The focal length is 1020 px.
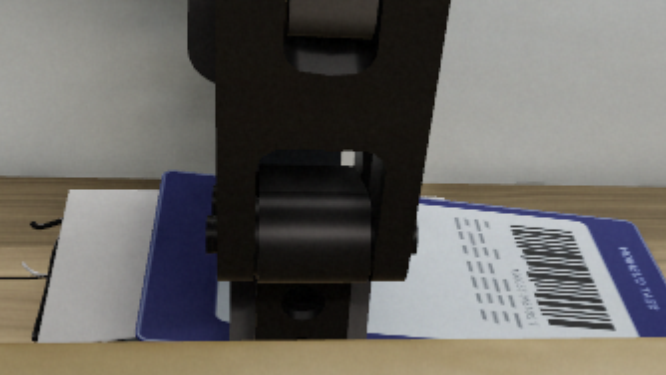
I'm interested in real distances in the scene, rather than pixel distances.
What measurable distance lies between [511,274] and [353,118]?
0.102m

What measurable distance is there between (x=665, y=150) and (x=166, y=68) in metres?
0.141

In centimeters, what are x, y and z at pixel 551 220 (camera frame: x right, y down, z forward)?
(5.0, 0.7, 22.9)

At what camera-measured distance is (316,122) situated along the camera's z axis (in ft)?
0.378

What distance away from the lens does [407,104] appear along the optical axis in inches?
4.49

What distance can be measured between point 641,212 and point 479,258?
89 millimetres

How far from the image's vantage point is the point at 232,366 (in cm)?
9.7

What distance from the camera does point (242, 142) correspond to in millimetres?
116

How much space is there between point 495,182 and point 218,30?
0.193 meters

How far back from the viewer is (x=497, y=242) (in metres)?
0.218

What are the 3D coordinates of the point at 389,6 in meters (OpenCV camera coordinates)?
(0.006, -0.019, 0.106)

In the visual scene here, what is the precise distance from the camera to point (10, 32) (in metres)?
0.263

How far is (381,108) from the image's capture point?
114 millimetres

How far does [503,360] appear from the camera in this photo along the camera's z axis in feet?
0.323

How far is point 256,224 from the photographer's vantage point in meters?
0.130

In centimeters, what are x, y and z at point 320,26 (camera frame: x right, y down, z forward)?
(-0.1, -1.7, 10.8)

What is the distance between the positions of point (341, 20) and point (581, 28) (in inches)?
6.91

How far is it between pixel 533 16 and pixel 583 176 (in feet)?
0.172
